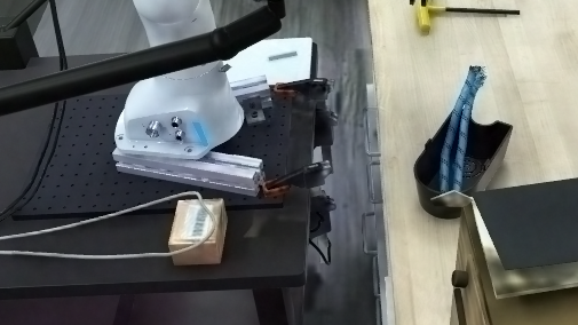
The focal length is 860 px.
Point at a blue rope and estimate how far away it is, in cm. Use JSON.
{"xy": [465, 119], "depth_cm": 127.6}
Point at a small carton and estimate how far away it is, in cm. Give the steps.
Pixel: (185, 220)
Endpoints: (172, 222), (209, 231)
Apparent span = √((209 − 172)² + (231 − 222)²) = 38 px
Physical span ≈ 6.3 cm
Depth = focal length × physical span ÷ apparent span = 860 × 6.3 ÷ 38 = 142.6 cm
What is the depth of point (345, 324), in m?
2.076
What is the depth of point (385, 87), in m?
1.450
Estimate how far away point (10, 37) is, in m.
1.734
